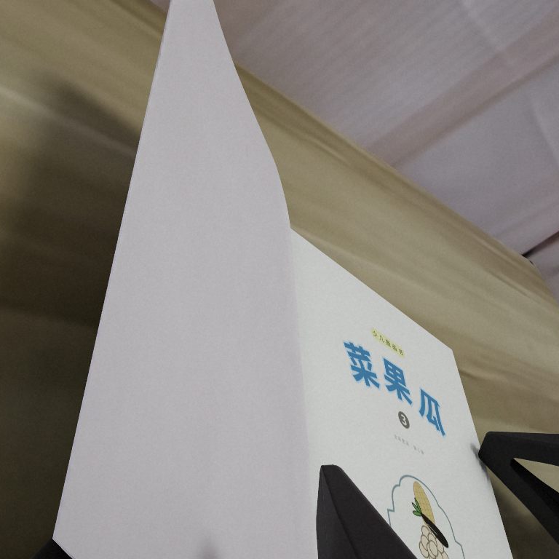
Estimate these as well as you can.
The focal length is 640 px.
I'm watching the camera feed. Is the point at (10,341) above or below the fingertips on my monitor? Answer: Above
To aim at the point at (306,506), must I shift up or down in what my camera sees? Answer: Down
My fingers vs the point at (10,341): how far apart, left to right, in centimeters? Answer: Left by 5.8cm
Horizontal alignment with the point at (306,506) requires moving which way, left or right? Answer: Right
